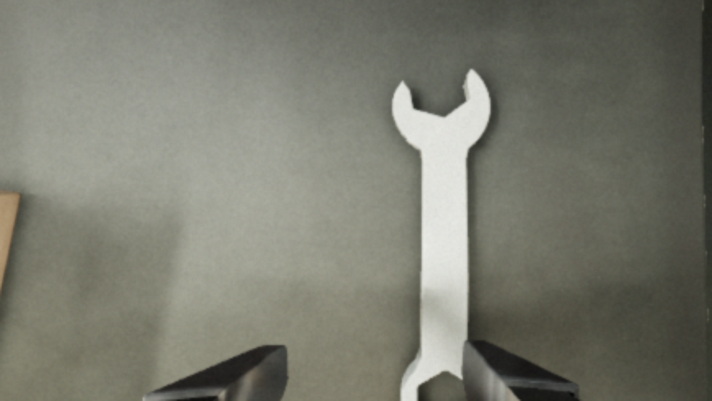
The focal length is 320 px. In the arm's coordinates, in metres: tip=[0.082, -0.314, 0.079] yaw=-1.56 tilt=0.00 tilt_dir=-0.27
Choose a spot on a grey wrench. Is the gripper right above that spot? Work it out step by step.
Grey wrench: pixel (443, 237)
Spot straight below the gripper: (387, 282)
Offset right in the image ≈ 0.024 m
Offset up in the image ≈ 0.023 m
Image right, in the arm's axes = (cos(yaw), sin(yaw)) = (cos(-1.56), sin(-1.56)) = (0.011, -1.000)
Image up, in the arm's axes = (-sin(yaw), cos(yaw)) = (1.000, 0.011)
Move = offset right * image right + offset up * image up = 0.024 * (0.011, -1.000) + 0.023 * (1.000, 0.011) = (0.023, -0.024) m
New position = tip + move = (0.082, -0.314) + (0.023, -0.024) = (0.105, -0.338) m
Length of the move = sqrt(0.023^2 + (-0.024)^2) = 0.033 m
Lined up (within 0.02 m)? 0.033 >= 0.02, so no
